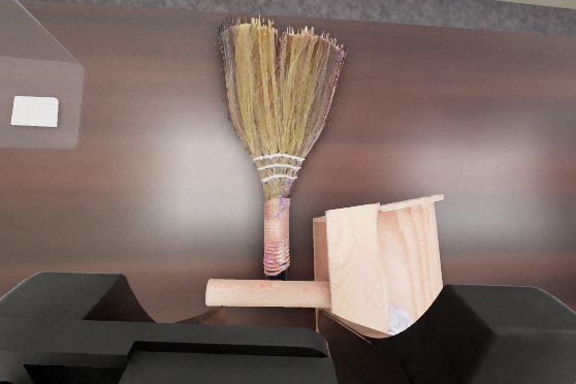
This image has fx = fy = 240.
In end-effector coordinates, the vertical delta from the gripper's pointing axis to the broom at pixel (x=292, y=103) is 0.11 m up.
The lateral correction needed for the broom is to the right.
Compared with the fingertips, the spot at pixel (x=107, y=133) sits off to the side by 0.19 m left.
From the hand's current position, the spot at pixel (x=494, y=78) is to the right.
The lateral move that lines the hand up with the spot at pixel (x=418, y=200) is 0.15 m right.
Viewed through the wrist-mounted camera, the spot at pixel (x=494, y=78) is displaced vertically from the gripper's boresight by 0.14 m up.
